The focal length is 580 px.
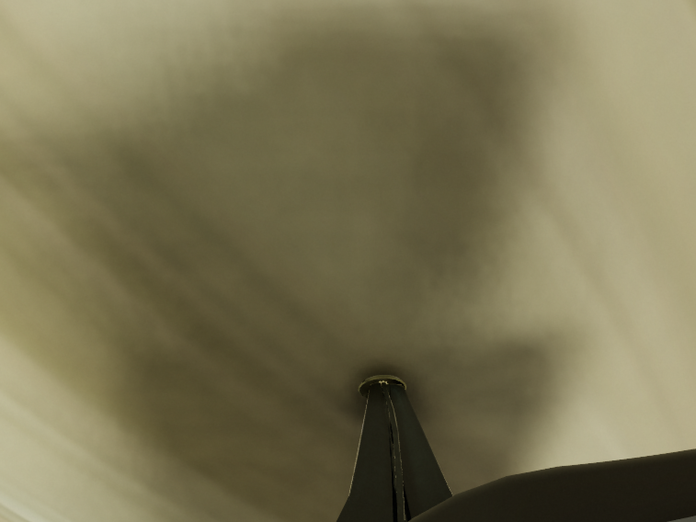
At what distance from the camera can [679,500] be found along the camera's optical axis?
1.5cm

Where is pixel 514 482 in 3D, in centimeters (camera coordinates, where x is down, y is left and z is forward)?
(0.7, -0.5, 1.8)

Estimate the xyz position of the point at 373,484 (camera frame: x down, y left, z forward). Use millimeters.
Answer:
(38, -4, 92)

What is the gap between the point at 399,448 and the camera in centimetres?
10.1

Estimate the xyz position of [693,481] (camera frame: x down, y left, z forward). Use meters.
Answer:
(0.007, -0.012, 0.016)

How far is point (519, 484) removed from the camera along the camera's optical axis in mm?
17

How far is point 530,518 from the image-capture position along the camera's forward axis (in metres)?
0.02

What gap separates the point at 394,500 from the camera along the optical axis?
89 millimetres

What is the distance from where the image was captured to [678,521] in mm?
14

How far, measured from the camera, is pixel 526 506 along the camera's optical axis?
0.02m

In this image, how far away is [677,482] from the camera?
0.02m

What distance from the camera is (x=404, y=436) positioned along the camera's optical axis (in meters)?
0.10
